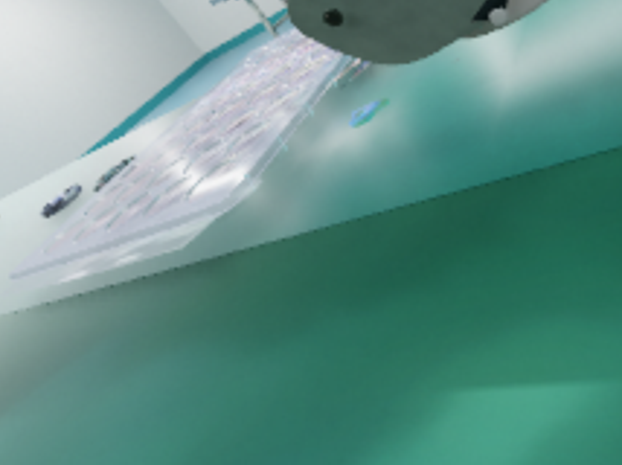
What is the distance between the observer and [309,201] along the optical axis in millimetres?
257

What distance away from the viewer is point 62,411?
0.868ft

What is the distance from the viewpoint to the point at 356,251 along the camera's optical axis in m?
0.20

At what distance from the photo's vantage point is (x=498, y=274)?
14.3cm

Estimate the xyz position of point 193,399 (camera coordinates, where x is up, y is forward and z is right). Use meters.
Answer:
(-0.049, 0.204, -0.032)

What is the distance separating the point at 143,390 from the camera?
231 mm

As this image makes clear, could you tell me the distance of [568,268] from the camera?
12.7 centimetres

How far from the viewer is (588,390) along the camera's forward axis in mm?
105

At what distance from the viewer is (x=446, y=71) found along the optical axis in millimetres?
267

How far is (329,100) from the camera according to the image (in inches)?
14.01
